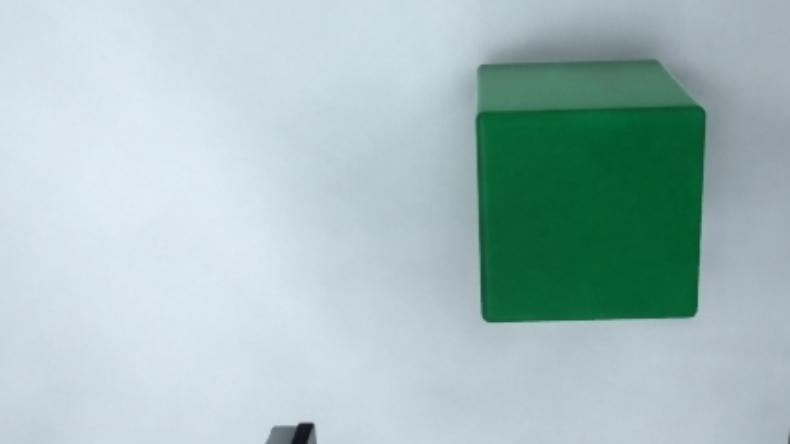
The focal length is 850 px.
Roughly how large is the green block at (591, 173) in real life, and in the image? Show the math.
True span: about 6.5 cm
Edge pixels: (588, 61), (595, 320)
Span in pixels = sqrt((595 - 588)^2 + (320 - 61)^2) = 259 px
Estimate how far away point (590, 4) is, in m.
0.224
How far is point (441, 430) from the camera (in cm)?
25.8
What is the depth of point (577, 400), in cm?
25.6
